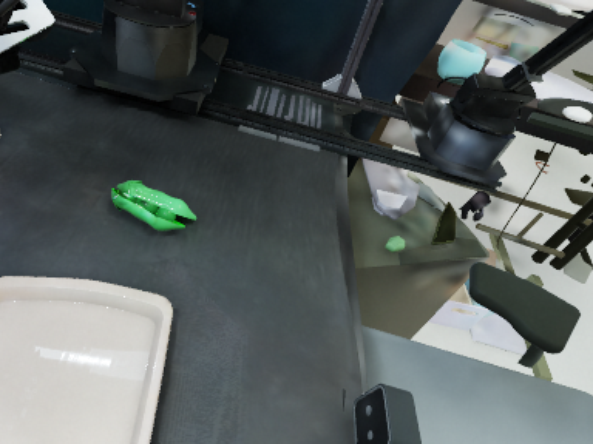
Question: I'm checking: the surface at <399, 50> further than 0.3 m from the camera? Return JSON.
Answer: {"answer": true}

Question: What is the true 3D distance from the surface at <28, 238> to the surface at <144, 96>? In m, please. Return JSON.
Answer: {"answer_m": 0.251}

Question: Which would the camera see as farther away: the surface at <27, 14> or the surface at <79, 94>? Return JSON.
Answer: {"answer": "surface at <79, 94>"}

Question: The surface at <60, 393> — depth? In m, please. Return JSON.
Answer: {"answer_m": 0.261}

Question: Is the gap between the camera and the surface at <150, 79> smaller than 0.3 m? Return JSON.
Answer: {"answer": false}

Question: What is the distance between the camera and the surface at <144, 96>? In m, please. Return JSON.
Answer: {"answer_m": 0.510}

